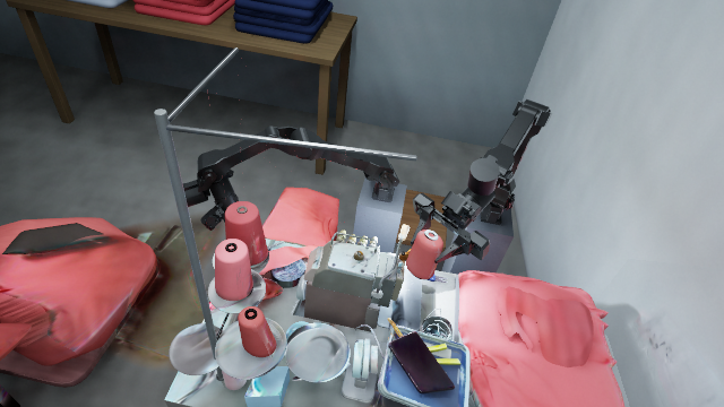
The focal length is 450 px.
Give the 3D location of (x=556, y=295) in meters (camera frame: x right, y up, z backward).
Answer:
(0.557, -0.265, -1.282)

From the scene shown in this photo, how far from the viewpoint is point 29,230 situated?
155.0 cm

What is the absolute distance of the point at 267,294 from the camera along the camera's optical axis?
120.5 centimetres

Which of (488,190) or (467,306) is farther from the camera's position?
(467,306)

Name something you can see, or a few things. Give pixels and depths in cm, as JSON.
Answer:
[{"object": "smartphone", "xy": [415, 366], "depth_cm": 96.9}, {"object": "red thread cone", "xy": [420, 267], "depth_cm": 93.6}, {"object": "pink thread cone", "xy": [251, 322], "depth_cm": 85.7}, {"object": "red-pink cloth", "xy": [568, 323], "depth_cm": 120.7}]

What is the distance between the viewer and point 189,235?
0.713 m

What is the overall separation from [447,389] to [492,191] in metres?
0.426

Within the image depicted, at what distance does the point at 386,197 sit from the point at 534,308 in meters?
0.525

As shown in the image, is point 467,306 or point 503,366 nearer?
point 503,366

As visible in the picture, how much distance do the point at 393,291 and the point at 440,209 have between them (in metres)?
0.966

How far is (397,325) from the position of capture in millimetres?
1095

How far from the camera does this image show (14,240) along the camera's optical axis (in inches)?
59.63

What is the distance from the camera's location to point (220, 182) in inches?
46.74

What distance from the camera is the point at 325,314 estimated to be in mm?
1202

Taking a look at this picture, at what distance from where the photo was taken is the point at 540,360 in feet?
3.690

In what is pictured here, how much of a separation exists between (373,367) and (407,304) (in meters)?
0.225

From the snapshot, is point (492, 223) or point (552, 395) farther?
point (492, 223)

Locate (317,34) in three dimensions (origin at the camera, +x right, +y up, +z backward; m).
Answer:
(-0.249, 0.941, -2.482)
